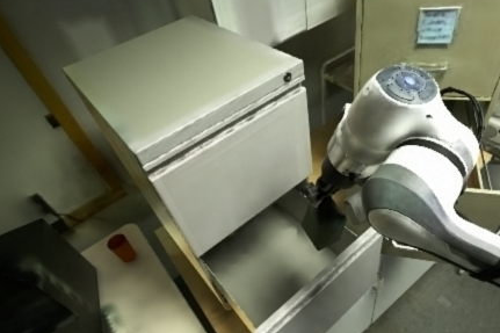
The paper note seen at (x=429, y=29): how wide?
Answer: Best guess: 7.3 centimetres.
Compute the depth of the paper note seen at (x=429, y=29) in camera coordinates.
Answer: It's roughly 80.5 centimetres from the lens.
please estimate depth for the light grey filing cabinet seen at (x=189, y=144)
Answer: It's 60.3 centimetres away.
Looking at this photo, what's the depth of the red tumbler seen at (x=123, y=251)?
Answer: Roughly 137.6 centimetres.
